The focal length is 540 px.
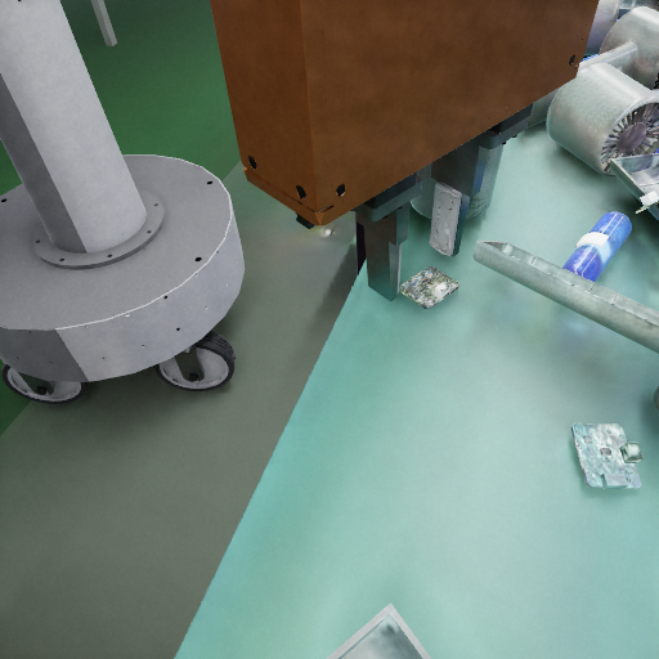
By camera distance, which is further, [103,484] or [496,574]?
[103,484]

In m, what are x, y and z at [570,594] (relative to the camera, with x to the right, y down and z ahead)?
(0.083, 0.091, 0.185)

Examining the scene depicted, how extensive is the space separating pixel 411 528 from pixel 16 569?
1.005 meters

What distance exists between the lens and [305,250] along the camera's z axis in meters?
1.485

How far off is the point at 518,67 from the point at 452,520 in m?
0.175

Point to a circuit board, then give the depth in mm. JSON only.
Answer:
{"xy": [435, 281], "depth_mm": 287}

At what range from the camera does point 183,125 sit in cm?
201.2

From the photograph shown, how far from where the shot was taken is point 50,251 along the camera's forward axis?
98.9cm

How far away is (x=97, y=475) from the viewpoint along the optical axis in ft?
3.475

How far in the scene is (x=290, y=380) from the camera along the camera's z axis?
1189 mm

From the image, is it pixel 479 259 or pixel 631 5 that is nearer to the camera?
pixel 479 259

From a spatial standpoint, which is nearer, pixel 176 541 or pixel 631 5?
pixel 631 5

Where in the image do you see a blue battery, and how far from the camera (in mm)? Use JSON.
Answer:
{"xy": [601, 241], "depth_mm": 277}

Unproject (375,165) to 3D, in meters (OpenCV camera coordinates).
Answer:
(0.015, -0.055, 0.180)

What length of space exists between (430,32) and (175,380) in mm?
1065

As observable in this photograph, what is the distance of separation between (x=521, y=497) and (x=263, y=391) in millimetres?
990

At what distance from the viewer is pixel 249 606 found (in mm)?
188

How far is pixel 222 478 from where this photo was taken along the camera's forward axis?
1.040m

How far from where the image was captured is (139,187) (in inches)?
44.72
